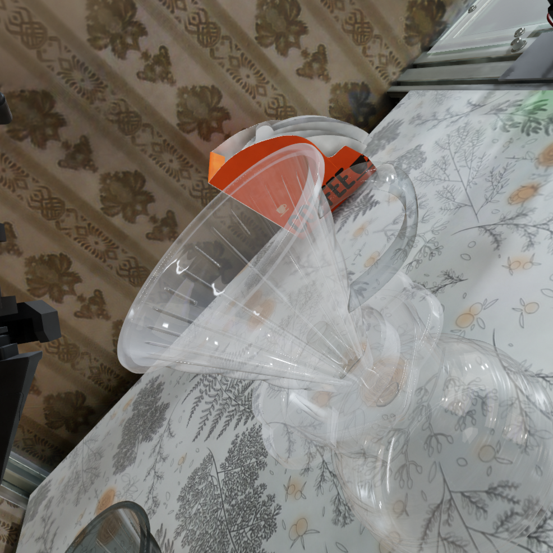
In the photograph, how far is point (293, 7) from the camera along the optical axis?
0.662 meters

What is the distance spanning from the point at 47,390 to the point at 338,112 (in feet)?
1.761

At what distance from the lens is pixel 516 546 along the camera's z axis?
0.763 ft

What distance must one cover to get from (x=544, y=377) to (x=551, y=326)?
3.2cm

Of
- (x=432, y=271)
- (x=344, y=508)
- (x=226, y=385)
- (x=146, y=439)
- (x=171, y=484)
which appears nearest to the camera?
(x=344, y=508)

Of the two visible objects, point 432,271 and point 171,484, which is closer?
point 432,271

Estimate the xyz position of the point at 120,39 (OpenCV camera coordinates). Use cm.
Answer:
(-17.9, -27.2, 62.7)

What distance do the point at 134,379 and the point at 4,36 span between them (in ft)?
1.479

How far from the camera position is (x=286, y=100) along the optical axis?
0.695 m

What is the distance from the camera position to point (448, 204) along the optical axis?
440 millimetres

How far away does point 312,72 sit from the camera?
0.691m

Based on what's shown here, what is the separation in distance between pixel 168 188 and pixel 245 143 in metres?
0.158

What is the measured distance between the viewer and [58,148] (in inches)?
25.46

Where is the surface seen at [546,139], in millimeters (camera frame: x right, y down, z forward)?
(198, -101, 402)

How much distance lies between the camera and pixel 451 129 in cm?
51.8

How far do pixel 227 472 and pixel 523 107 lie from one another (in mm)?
379

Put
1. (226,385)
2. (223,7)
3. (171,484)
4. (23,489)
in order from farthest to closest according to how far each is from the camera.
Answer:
1. (23,489)
2. (223,7)
3. (226,385)
4. (171,484)

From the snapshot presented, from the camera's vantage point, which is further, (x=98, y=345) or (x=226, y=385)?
(x=98, y=345)

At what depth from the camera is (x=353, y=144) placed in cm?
57.0

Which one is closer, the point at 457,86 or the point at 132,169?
the point at 457,86

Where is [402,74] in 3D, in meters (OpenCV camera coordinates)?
(0.166, -0.265, 0.719)

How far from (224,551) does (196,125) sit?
1.606 feet

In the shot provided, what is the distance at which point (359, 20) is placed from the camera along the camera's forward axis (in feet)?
2.250
